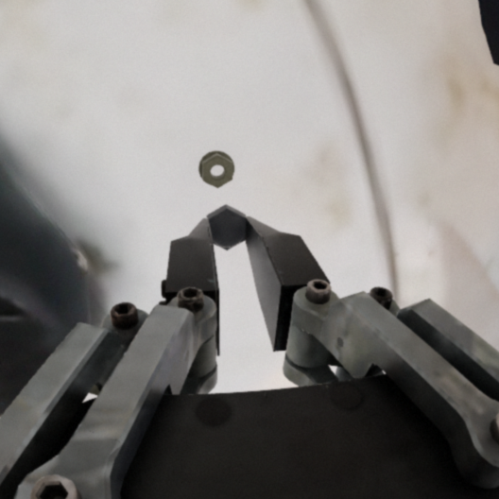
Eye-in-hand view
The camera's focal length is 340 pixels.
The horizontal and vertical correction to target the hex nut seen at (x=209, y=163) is 0.5 centimeters to the left and 1.7 centimeters up.
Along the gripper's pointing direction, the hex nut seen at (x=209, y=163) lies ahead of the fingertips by 3.2 centimeters.
